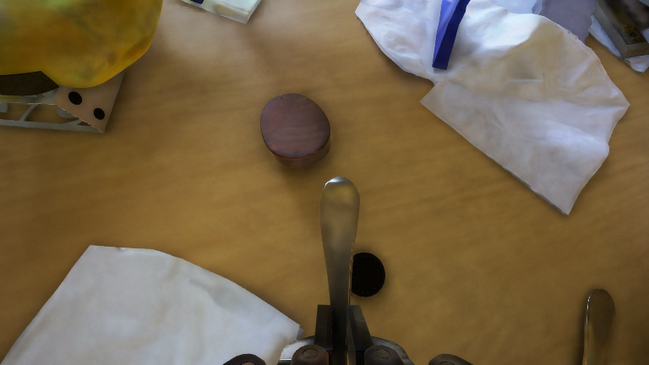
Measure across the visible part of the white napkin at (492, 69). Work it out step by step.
Actual span ≈ 14.2 cm
Edge pixels: (450, 125), (536, 14)
Span in the image = √((536 − 450)² + (125 − 14)²) = 140 px
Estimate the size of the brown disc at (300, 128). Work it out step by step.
Actual span ≈ 5.4 cm
Edge pixels: (263, 140), (328, 119)
Span in the image = √((328 − 263)² + (140 − 119)²) = 68 px
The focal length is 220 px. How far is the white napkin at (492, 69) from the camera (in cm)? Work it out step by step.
Distance from the camera = focal length × actual span / span in the image = 220 × 14.2 / 140 = 22.3 cm
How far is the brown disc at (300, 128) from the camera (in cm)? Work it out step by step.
Distance from the camera = focal length × actual span / span in the image = 220 × 5.4 / 68 = 17.5 cm
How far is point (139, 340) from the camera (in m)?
0.15
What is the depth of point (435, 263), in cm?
17.9
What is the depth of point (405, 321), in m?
0.17
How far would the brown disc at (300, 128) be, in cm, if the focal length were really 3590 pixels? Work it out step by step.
Distance from the camera = focal length × actual span / span in the image = 3590 × 5.4 / 68 = 285.1 cm
